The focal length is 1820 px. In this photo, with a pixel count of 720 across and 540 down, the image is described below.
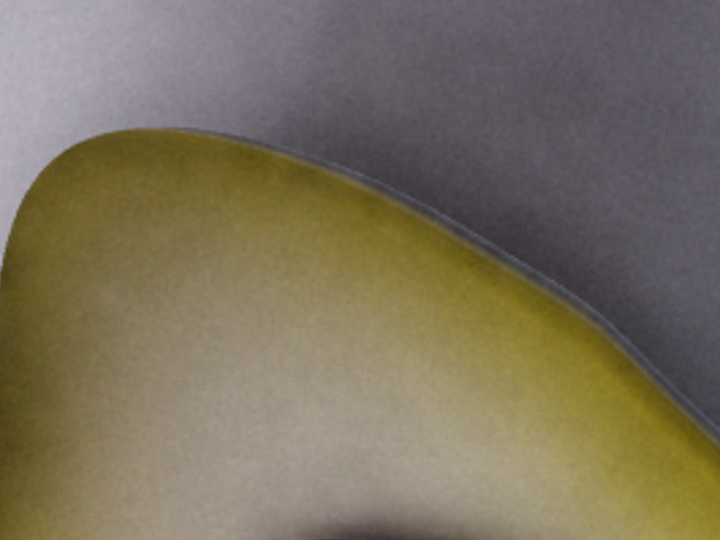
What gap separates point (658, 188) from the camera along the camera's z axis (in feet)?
0.49

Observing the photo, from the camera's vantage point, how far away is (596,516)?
0.407 ft

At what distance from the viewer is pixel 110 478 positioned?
0.13m

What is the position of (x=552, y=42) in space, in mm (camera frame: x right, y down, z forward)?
(16, -19, 148)

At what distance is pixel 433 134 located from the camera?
0.499ft

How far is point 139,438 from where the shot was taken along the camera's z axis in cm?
12.9

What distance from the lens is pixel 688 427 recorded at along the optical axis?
12.2 centimetres

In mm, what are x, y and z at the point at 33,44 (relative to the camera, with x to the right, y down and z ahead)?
(-28, -19, 155)

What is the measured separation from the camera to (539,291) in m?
0.12

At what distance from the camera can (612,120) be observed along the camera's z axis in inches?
5.88

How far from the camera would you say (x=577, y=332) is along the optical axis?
121 millimetres
